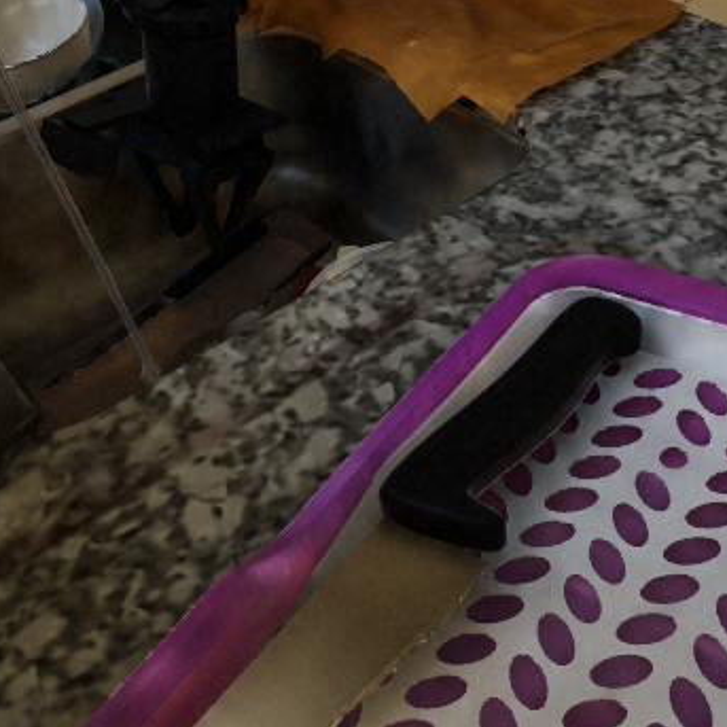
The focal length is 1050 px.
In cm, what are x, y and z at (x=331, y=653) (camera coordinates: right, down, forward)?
(-0.9, 8.7, 31.7)

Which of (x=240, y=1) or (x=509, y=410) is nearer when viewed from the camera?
(x=509, y=410)

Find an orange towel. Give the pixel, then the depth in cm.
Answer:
(507,13), 65.7 cm

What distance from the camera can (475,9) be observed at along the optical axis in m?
0.666

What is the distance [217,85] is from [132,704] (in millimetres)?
451

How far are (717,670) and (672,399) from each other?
11.2 cm

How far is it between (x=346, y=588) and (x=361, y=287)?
185mm

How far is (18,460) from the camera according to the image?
1.445 feet

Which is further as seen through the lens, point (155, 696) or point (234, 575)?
point (234, 575)

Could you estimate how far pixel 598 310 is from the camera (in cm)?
40.4

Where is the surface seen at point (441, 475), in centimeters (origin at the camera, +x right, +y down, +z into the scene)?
(2.6, 3.7, 34.6)

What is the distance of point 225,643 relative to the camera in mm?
318

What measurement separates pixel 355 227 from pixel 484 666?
490mm

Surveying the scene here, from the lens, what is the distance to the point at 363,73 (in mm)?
704

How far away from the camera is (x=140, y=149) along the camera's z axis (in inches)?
27.50

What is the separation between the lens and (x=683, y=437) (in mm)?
374

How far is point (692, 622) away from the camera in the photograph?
320 mm

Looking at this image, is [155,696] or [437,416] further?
[437,416]
